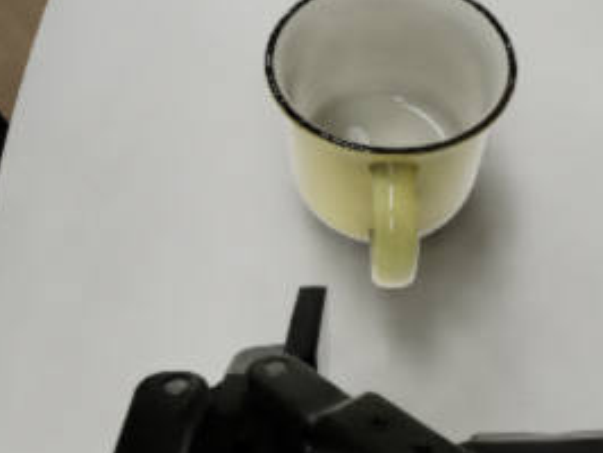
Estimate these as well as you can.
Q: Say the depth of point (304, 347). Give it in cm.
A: 12.5 cm
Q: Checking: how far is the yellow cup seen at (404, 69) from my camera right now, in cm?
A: 29.6 cm
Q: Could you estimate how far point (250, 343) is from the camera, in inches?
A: 10.7 in
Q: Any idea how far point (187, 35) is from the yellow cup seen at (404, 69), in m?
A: 0.143 m
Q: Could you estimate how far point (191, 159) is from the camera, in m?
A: 0.321 m
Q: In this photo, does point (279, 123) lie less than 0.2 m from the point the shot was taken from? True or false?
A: false
